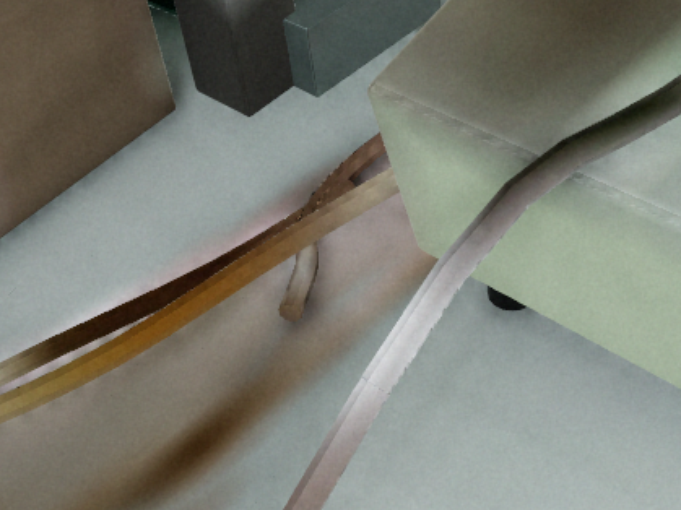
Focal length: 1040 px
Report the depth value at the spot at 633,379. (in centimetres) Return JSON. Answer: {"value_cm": 36}
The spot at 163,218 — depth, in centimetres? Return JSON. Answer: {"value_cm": 44}
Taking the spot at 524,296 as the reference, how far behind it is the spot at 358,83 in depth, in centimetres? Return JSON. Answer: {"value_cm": 16}
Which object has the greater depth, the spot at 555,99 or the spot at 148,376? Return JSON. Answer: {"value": "spot at 148,376"}
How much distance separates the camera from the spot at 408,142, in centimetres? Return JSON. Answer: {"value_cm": 31}
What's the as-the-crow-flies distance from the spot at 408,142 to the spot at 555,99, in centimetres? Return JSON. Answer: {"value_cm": 5}
